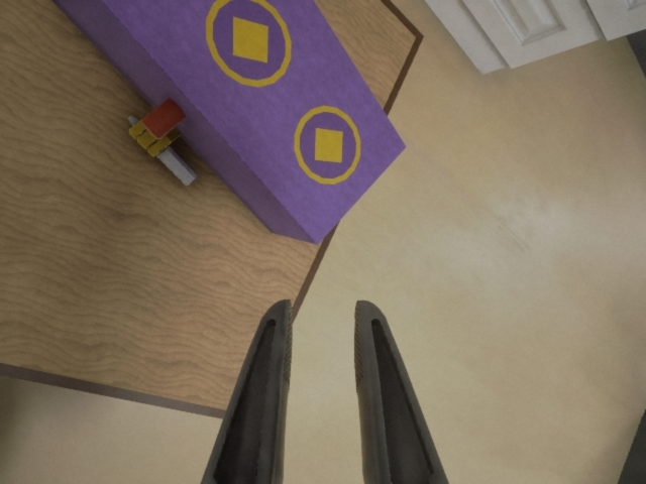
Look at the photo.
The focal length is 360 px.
[INFO] depth reading for the box @ (x=229, y=58): 0.219 m
[INFO] depth reading for the spot at (x=495, y=129): 0.909 m
[INFO] depth reading for the spot at (x=279, y=330): 0.104 m
[INFO] depth reading for the spot at (x=512, y=156): 0.953 m
[INFO] depth reading for the spot at (x=458, y=257): 0.900 m
[INFO] depth reading for the spot at (x=200, y=367): 0.332 m
[INFO] camera-to-spot at (x=555, y=142) distance: 1.035 m
[INFO] the box @ (x=229, y=58) → the spot at (x=512, y=156) length: 0.928 m
